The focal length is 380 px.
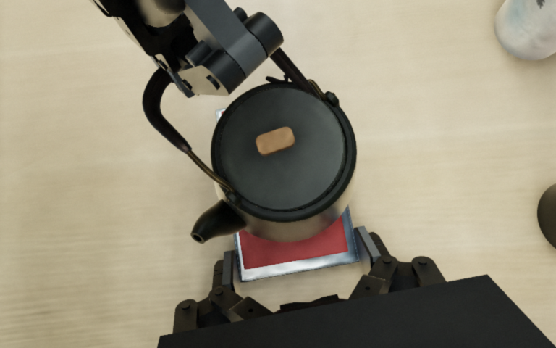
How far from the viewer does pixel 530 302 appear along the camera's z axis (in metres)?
0.257

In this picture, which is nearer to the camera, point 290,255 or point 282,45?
point 290,255

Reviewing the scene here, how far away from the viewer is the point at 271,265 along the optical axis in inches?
9.95

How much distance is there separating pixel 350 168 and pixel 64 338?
0.736 ft

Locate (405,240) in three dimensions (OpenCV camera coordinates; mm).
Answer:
(90, 47, 267)

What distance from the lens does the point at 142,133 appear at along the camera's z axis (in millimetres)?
287

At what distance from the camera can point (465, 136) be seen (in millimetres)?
281

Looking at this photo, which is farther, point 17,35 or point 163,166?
point 17,35

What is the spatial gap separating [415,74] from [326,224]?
146 mm

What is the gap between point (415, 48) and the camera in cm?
29.7

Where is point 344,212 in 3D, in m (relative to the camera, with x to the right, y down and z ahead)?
(0.045, 0.026, 0.259)

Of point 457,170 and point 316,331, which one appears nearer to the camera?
point 316,331

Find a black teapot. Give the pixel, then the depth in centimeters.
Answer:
(286, 229), 21.0 centimeters

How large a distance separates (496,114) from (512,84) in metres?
0.028

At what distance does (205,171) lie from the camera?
19.3cm

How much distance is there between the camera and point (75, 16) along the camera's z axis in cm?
30.9

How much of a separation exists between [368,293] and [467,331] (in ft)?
0.336

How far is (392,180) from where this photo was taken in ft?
0.905
